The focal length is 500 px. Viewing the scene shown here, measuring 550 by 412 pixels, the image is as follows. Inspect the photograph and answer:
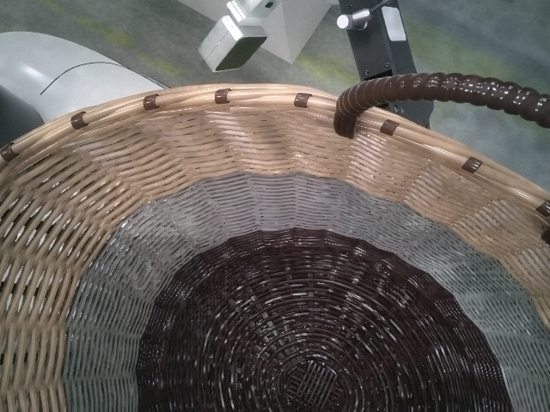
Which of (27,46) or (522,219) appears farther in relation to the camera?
(27,46)

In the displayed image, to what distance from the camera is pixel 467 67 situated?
3.861 feet

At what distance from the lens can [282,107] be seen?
0.263 metres

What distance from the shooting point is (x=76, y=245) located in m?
0.342

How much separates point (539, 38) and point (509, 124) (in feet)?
0.745

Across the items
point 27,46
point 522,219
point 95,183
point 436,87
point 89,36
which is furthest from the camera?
point 89,36

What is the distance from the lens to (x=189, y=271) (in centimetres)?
50.3

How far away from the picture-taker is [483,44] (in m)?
1.183

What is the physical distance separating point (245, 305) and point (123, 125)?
307 mm

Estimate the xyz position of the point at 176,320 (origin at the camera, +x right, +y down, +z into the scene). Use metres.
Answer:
(-0.102, 0.119, 0.519)

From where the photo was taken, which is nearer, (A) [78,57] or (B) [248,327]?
(B) [248,327]

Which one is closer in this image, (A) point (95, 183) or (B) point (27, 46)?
(A) point (95, 183)

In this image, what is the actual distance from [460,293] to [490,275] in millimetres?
67

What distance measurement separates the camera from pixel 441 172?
277 mm

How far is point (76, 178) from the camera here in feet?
0.996

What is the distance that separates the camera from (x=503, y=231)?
0.301 metres

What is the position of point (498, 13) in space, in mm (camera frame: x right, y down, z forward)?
(539, -465, 1193)

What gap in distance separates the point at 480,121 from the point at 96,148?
1049 millimetres

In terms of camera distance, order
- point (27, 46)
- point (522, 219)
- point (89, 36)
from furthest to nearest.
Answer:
point (89, 36)
point (27, 46)
point (522, 219)

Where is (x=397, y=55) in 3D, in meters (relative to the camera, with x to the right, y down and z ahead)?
(0.081, -0.100, 0.328)

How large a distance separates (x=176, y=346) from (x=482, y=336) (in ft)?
0.998

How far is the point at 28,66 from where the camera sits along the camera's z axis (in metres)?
0.785
